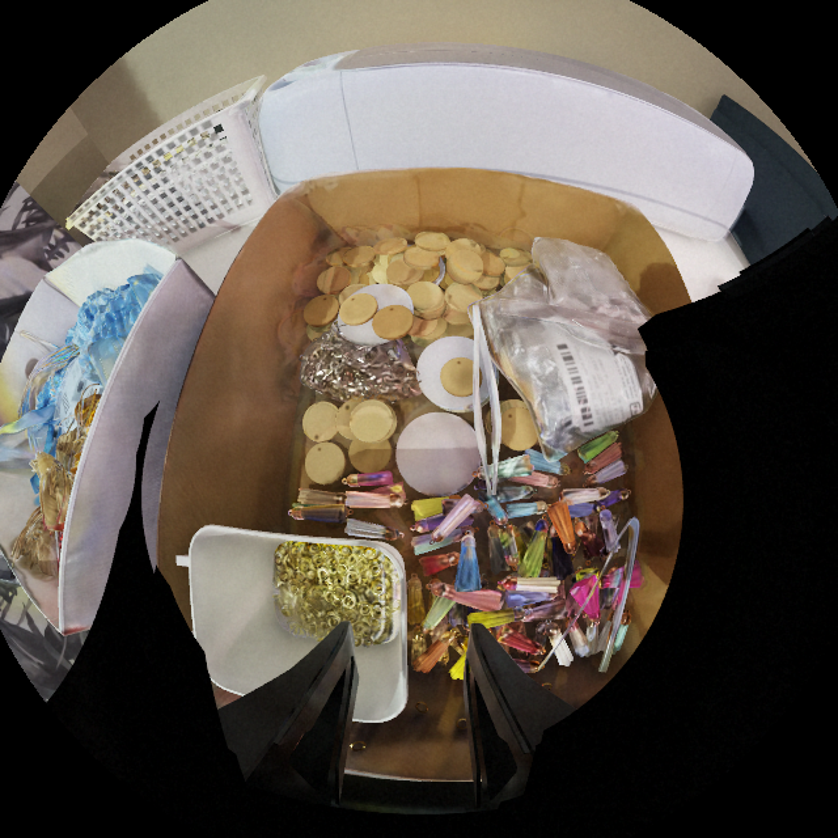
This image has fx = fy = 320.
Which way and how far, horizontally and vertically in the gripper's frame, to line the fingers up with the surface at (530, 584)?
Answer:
To line the gripper up with the surface at (530, 584) in its own frame, it should move 2.5 in right and 1.1 in down.
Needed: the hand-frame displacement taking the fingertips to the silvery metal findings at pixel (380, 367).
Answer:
About 0.8 in left, 3.2 in up and 4.9 in forward.
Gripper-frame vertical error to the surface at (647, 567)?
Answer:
The TCP, moving up or down in the end effector's frame to center on the surface at (647, 567), needs to go 1.1 in down.
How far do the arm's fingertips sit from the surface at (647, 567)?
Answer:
It measures 6.1 in.
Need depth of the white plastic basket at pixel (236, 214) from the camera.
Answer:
Maybe 10.2 in.
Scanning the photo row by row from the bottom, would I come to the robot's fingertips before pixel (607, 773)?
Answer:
No.
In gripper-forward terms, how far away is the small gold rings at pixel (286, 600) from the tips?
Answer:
Roughly 2.4 in.
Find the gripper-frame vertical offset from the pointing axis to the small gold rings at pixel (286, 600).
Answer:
The gripper's vertical error to the small gold rings at pixel (286, 600), expressed in its own frame, is 1.8 in down.
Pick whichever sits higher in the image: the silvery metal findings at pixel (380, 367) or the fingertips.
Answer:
The silvery metal findings at pixel (380, 367) is higher in the image.
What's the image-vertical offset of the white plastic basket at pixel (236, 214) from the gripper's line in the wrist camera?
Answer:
Move 10.1 in up.
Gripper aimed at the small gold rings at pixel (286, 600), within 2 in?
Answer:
No
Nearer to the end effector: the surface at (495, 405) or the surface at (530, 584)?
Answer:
The nearer one: the surface at (530, 584).
